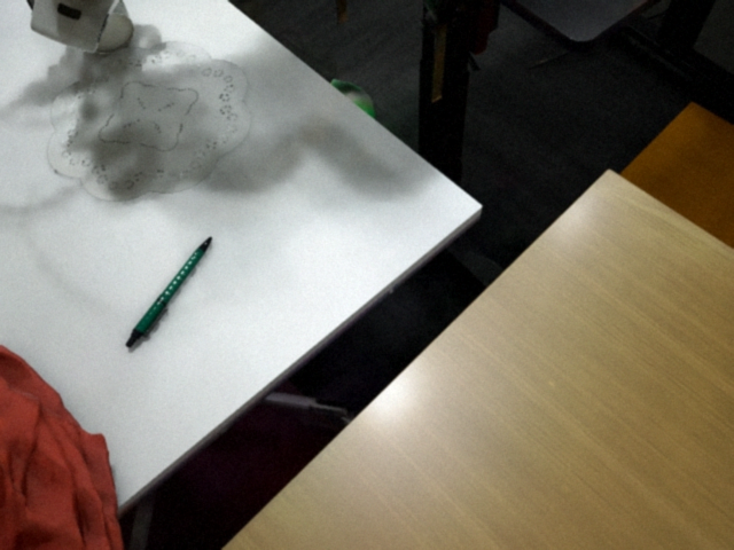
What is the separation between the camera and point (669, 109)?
1.716 meters

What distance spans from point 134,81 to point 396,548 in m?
0.631

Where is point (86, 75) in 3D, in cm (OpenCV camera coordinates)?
(-35.5, -25.4, 85.7)

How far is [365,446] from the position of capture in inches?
24.04

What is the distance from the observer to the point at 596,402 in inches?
24.41

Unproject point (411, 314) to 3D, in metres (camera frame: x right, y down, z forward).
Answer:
(0.096, 0.086, 1.470)

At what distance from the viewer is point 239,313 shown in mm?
683

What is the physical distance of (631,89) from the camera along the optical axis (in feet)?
5.751

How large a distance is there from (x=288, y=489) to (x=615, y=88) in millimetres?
1521

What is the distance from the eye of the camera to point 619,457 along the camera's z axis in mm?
595

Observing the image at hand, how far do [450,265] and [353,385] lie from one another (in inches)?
13.93

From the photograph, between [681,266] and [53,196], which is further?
[53,196]

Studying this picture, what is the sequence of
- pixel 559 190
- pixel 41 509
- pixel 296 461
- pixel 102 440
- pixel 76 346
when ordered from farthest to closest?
pixel 559 190 → pixel 296 461 → pixel 76 346 → pixel 102 440 → pixel 41 509

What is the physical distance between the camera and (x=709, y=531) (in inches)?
22.16

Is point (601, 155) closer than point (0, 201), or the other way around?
point (0, 201)

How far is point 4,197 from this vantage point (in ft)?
2.521

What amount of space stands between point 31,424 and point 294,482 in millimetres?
223
